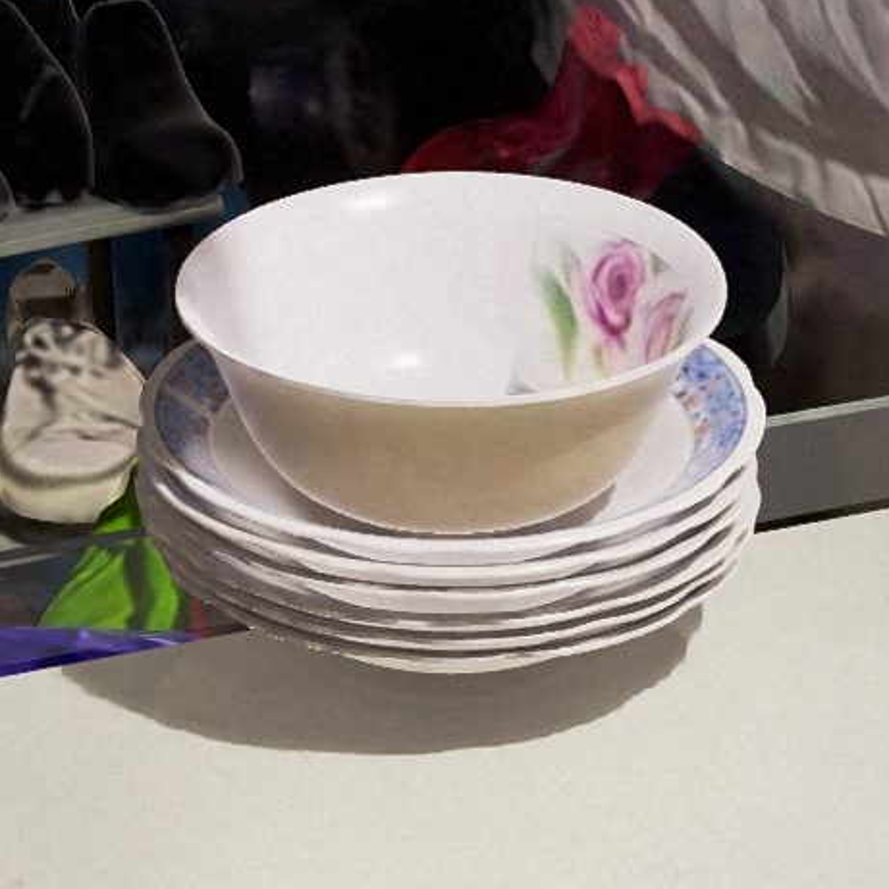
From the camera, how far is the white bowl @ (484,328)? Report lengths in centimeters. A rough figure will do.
119
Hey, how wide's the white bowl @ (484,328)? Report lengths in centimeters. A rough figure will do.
15
